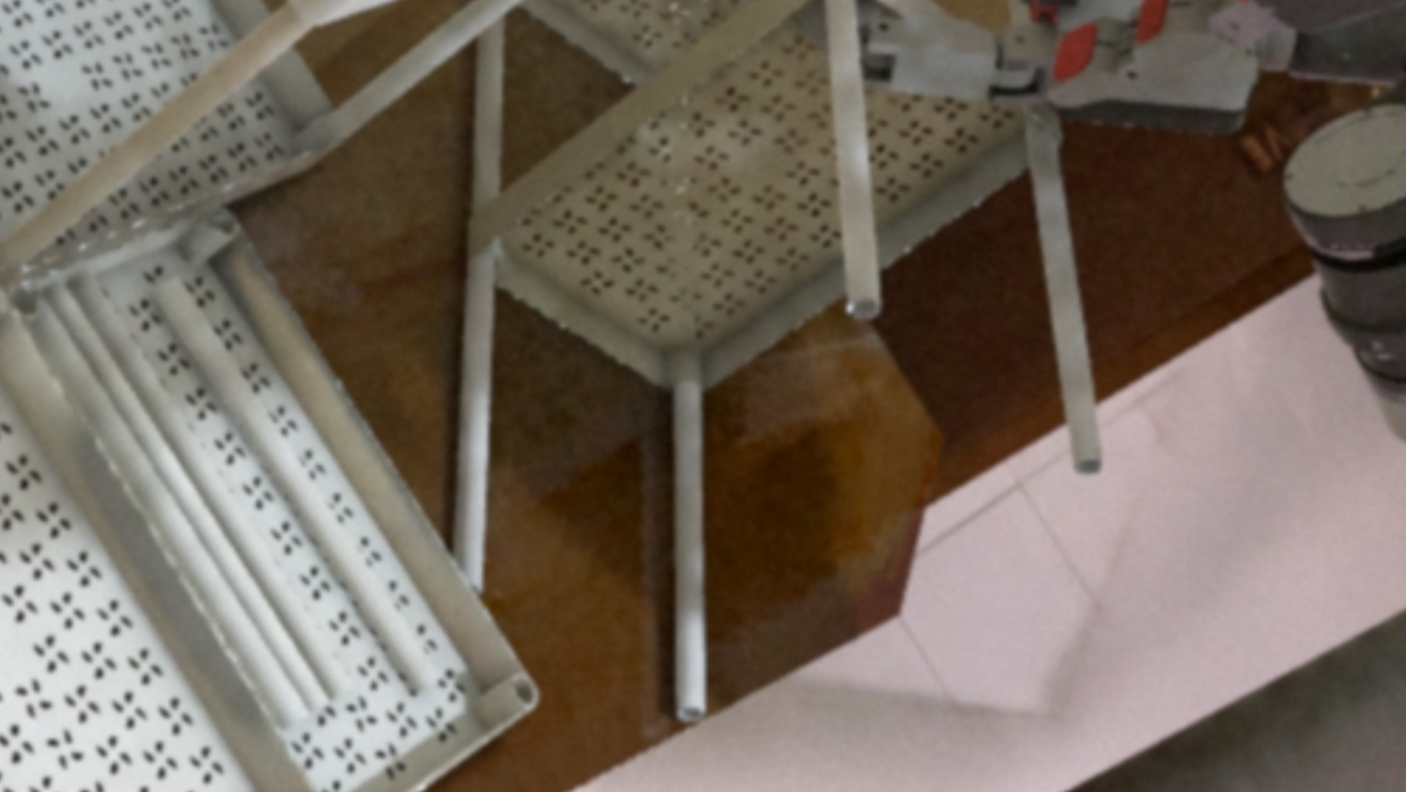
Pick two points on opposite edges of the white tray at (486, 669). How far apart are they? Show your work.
Real size ≈ 33.4 cm
Opposite edges: (136, 236), (423, 785)
Apparent size = √((423 − 136)² + (785 − 236)²) = 619 px
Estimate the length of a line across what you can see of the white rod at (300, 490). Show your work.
Real size ≈ 25.9 cm
Opposite edges: (163, 282), (430, 687)
Apparent size = √((430 − 163)² + (687 − 282)²) = 485 px
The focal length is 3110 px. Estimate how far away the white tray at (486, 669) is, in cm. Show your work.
Depth = focal length × real size ÷ apparent size = 3110 × 33.4 ÷ 619 = 167.8 cm
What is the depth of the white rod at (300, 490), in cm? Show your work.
Depth = focal length × real size ÷ apparent size = 3110 × 25.9 ÷ 485 = 166.1 cm
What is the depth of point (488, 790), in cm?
166.5
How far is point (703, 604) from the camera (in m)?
1.896
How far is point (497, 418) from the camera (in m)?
1.850
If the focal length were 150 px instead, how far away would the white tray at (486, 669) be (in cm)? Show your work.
Depth = focal length × real size ÷ apparent size = 150 × 33.4 ÷ 619 = 8.1 cm
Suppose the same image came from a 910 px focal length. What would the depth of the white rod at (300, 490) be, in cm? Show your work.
Depth = focal length × real size ÷ apparent size = 910 × 25.9 ÷ 485 = 48.6 cm
